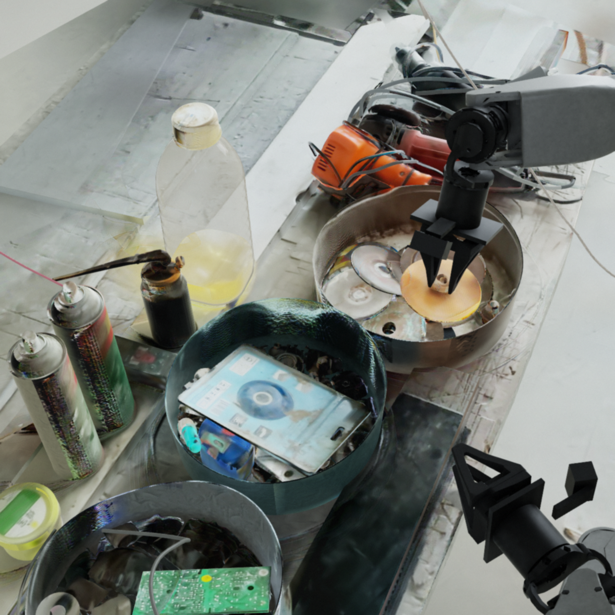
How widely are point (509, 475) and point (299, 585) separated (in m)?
0.292

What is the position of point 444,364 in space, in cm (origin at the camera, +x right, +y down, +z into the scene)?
(18.3, 7.6, 135.7)

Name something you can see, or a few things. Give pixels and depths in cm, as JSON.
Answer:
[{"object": "long dark slab", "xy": [356, 533], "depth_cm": 120.5}, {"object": "grey rectangular slab", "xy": [112, 174], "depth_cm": 163.6}, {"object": "spray can", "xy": [39, 381], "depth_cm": 111.2}, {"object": "light blue rectangular slab", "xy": [265, 405], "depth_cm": 128.3}]

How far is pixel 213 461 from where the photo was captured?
122.8cm

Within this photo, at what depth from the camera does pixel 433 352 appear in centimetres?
132.8

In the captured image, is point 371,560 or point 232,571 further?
point 371,560

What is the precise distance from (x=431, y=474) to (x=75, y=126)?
0.886 meters

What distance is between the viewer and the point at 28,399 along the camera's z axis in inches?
45.02

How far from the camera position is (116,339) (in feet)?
4.515

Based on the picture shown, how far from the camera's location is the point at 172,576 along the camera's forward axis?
110.5 centimetres

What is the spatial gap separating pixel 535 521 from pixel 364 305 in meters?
0.476

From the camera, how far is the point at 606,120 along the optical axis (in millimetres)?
1179

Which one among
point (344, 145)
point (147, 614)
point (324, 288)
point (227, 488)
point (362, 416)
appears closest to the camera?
point (147, 614)

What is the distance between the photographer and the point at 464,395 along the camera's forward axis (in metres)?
1.327

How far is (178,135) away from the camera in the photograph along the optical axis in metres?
1.246

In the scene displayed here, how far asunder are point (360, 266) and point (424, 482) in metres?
0.335

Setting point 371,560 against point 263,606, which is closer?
point 263,606

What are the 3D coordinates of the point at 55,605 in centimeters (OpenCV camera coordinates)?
(-27.5, 32.6, 110.8)
